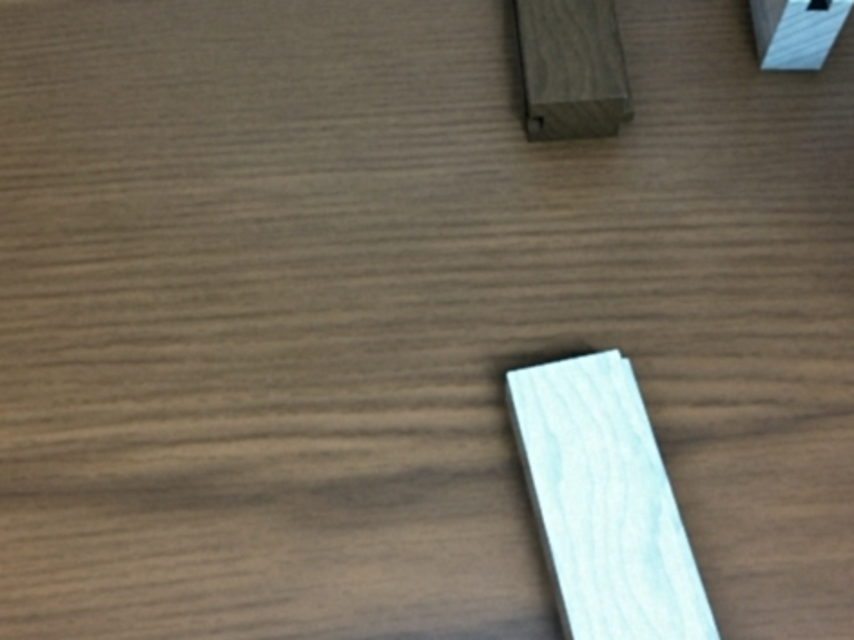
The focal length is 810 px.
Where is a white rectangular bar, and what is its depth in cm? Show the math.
Location: (615, 472)
Opposite edges: (553, 585), (687, 544)
Apparent size = √((687 - 553)² + (585 - 544)²) = 140 px
True size ≈ 3.5 cm
Depth = focal length · true size / apparent size = 810 · 3.5 / 140 = 20.2 cm
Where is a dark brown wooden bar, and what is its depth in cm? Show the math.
Location: (579, 19)
Opposite edges: (513, 19), (614, 7)
Apparent size = √((614 - 513)² + (19 - 7)²) = 102 px
True size ≈ 3.5 cm
Depth = focal length · true size / apparent size = 810 · 3.5 / 102 = 27.8 cm
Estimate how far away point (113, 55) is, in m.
0.296
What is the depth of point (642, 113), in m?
0.274
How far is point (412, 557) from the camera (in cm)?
21.4
